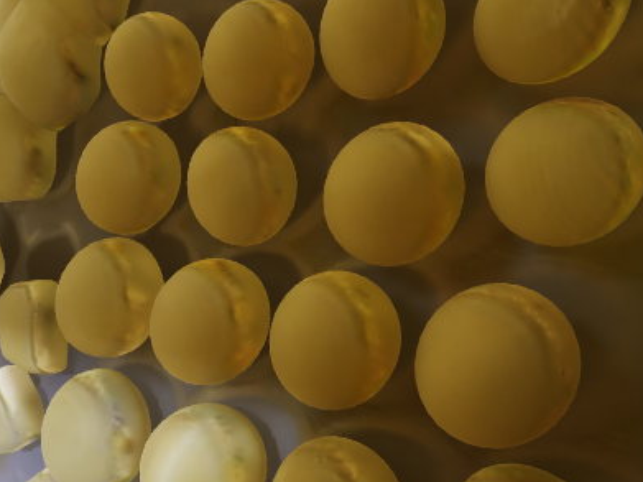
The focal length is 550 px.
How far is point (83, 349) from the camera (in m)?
0.231
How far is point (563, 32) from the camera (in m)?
0.164
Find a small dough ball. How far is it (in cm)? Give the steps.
Location: (138, 165)
Edge pixels: (128, 121), (128, 235)
Size in pixels = 235 - 121 = 114 px
True size ~ 4.9 cm
Distance = focal length * true size / size in pixels = 550 * 4.9 / 114 = 23.6 cm
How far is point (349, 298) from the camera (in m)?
0.181
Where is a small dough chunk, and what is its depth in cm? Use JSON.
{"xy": [12, 410], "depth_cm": 24.9}
